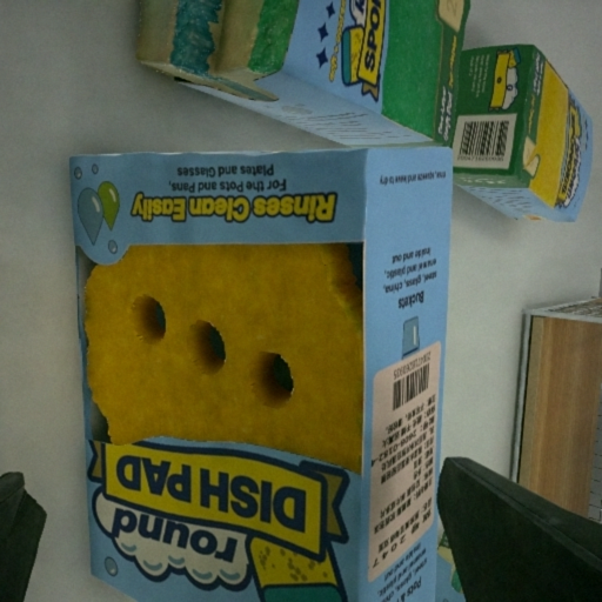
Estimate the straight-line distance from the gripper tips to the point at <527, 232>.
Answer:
approx. 0.417 m
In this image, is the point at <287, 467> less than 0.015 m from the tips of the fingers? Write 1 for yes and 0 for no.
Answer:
0
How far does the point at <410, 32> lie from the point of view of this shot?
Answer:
approx. 0.251 m
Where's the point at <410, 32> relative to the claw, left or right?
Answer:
right
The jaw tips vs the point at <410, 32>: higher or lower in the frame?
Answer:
lower
